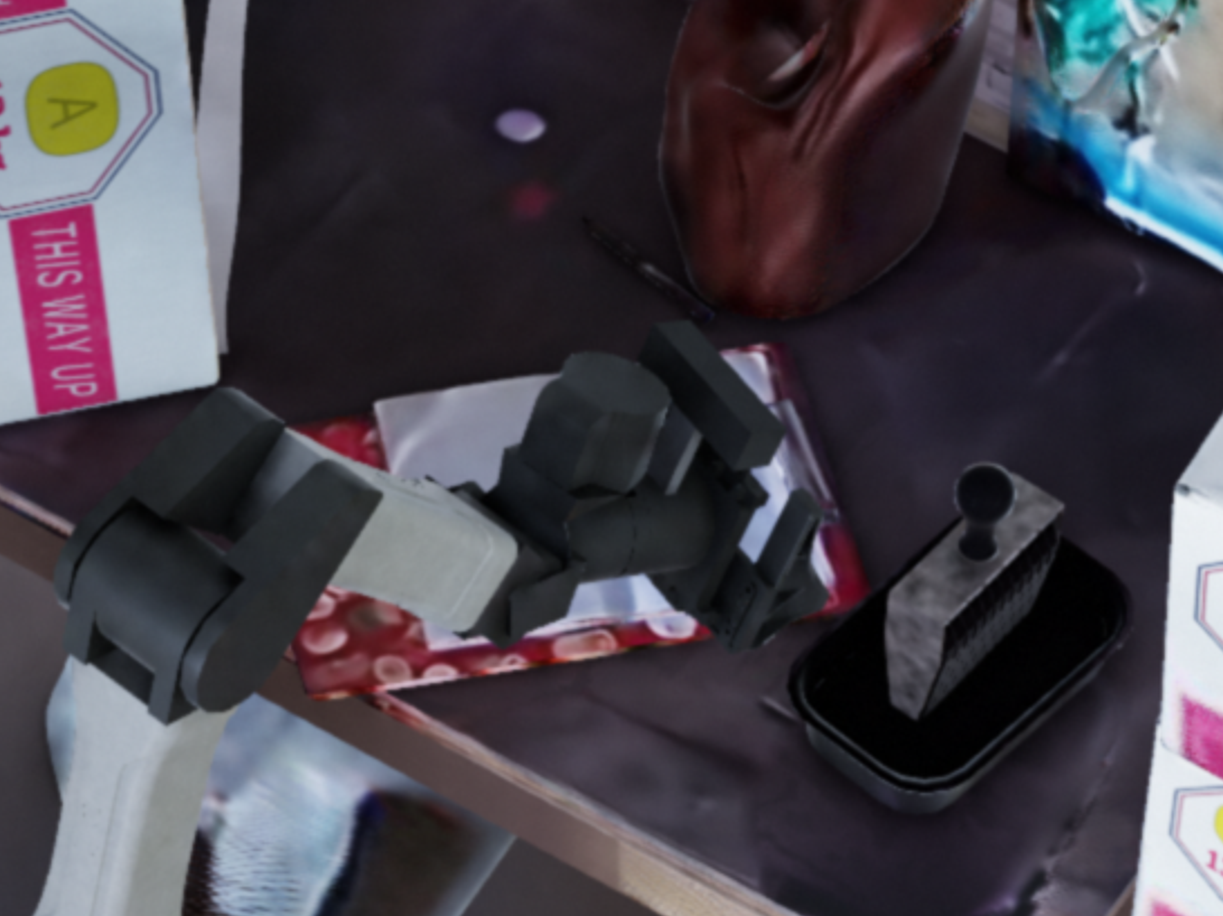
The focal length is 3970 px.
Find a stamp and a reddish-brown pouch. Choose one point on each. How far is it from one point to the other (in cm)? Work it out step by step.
Stamp: at (988, 565), depth ~ 229.6 cm
Reddish-brown pouch: at (856, 68), depth ~ 243.6 cm
Difference across the image ~ 32.3 cm
Depth difference = 243.6 - 229.6 = 14.0 cm
Total distance = sqrt(difference across the image**2 + depth difference**2) = sqrt(32.3**2 + 14.0**2) = 35.2 cm
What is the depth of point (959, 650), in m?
2.311
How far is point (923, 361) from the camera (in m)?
2.559
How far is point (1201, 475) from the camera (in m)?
1.911
